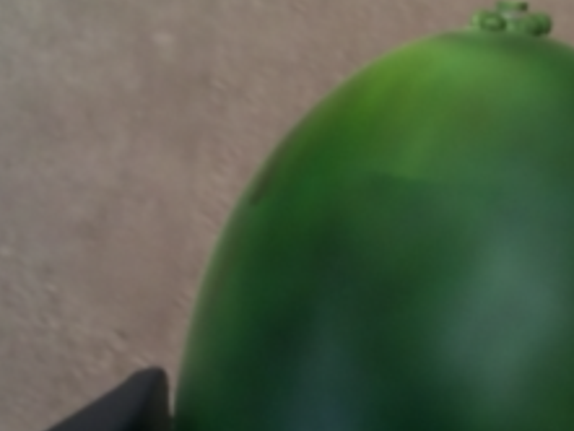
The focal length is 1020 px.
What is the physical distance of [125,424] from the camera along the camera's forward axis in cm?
9.0

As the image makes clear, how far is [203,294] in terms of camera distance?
90 millimetres

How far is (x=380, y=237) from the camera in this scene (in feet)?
0.245

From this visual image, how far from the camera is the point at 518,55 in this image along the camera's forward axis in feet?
0.265

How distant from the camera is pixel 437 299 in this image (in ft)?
0.235

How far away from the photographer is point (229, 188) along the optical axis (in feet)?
0.635

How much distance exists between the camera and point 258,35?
0.183 meters

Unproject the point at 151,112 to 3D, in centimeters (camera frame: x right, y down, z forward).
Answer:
(-2.5, -1.9, 19.0)

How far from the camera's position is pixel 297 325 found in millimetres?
77

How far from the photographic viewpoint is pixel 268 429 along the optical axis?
0.255 ft
